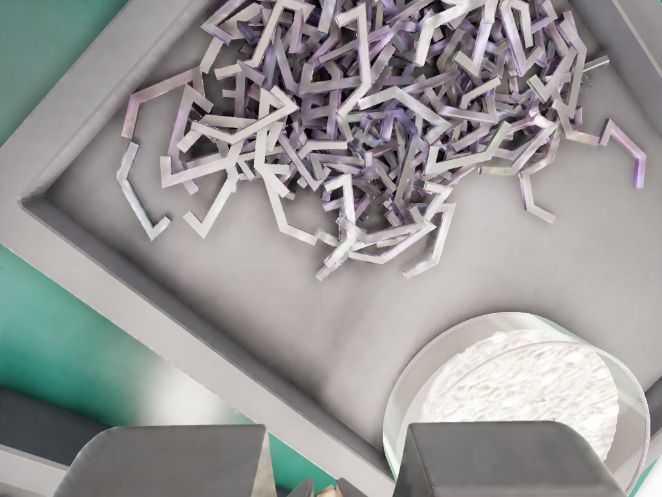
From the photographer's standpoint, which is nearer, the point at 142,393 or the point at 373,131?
the point at 373,131

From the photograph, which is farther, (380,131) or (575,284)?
(575,284)

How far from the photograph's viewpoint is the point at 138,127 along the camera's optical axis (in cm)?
15.7

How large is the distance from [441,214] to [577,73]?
2.88 inches

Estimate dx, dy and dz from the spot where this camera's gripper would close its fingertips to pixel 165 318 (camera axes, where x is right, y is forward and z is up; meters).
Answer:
(-0.056, 0.008, 0.056)

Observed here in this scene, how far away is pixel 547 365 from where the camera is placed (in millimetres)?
192

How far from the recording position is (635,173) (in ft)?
0.643

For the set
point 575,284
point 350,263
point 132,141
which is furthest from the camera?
point 575,284

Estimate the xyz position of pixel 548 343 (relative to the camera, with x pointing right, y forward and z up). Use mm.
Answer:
(84, 170, -37)

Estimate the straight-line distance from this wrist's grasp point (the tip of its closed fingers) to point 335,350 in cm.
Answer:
5.7

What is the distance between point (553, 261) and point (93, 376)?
20.9cm

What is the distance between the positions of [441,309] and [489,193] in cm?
5.4

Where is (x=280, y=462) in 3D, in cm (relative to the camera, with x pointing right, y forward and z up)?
(-2.5, 21.7, -10.5)

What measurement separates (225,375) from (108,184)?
8.2 cm

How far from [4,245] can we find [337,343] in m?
0.126

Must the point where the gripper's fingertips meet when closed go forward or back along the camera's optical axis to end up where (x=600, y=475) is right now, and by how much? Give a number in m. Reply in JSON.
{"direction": "back", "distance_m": 0.104}

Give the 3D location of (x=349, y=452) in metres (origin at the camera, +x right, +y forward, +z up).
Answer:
(0.008, 0.184, -0.085)

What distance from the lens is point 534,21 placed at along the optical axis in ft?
0.535

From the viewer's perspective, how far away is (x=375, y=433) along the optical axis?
0.677 feet

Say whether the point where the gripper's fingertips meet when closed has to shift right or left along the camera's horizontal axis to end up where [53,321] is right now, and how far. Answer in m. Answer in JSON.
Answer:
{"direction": "left", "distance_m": 0.111}

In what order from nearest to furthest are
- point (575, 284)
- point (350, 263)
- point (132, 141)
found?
point (132, 141) < point (350, 263) < point (575, 284)

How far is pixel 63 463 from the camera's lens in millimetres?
166

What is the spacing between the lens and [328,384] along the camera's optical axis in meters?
0.196

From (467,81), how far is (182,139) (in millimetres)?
107

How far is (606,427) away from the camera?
0.207 meters

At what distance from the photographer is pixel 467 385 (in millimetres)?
188

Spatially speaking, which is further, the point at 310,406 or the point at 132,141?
the point at 310,406
